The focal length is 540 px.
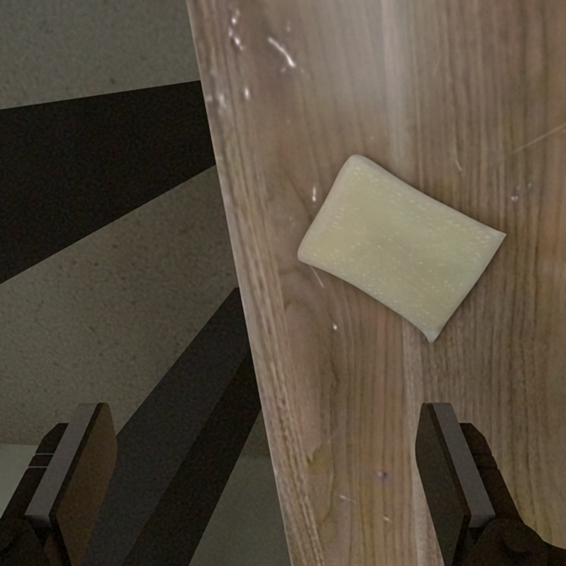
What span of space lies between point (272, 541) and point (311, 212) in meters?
1.18

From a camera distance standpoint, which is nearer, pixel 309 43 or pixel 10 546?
pixel 10 546

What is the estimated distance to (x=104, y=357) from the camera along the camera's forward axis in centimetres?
158.1

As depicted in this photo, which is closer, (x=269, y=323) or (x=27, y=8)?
(x=269, y=323)

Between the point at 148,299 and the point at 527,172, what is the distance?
127.3 cm

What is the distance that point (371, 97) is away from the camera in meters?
0.30

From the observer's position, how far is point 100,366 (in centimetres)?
159.9

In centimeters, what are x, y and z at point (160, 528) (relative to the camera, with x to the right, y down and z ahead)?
(-16.0, 32.2, 70.2)

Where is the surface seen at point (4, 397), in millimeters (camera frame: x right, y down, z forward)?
(-913, 374, 1753)

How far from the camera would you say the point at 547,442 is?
0.36 metres

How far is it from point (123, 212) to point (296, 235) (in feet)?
1.23

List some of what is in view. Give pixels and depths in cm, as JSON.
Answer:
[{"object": "cream rectangular sheet", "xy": [412, 274], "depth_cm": 32.5}]

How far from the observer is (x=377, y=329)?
35.7cm

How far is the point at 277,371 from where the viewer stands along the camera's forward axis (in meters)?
0.39

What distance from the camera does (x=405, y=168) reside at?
0.31m

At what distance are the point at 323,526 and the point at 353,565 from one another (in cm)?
4.6

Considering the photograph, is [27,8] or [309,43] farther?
[27,8]

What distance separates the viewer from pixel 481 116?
0.29 metres
